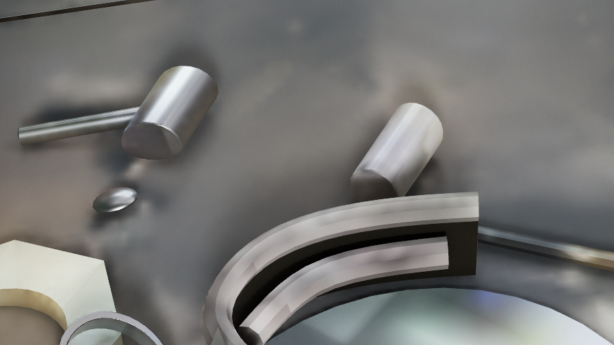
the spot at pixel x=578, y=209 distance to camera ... 59.1 centimetres
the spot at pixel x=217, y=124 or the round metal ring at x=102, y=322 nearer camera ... the round metal ring at x=102, y=322
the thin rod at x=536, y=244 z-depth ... 57.5 centimetres
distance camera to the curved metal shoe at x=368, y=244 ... 56.6 centimetres
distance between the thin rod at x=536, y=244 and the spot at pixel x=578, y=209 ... 2.5 centimetres
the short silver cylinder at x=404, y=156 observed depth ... 59.5 centimetres
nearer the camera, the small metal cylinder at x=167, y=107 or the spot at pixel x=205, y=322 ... the spot at pixel x=205, y=322
